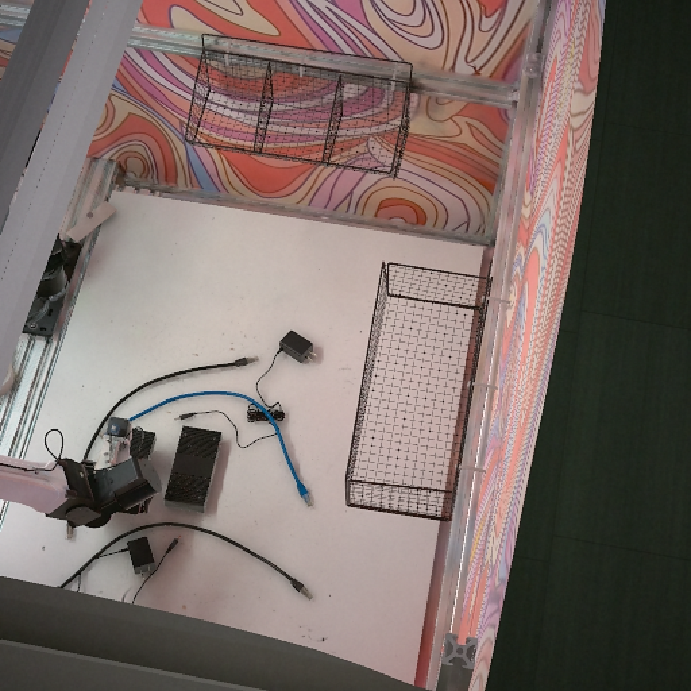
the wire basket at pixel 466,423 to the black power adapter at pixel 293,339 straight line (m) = 0.63
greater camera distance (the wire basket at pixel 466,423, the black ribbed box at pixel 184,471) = black ribbed box
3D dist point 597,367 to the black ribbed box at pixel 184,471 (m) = 1.37
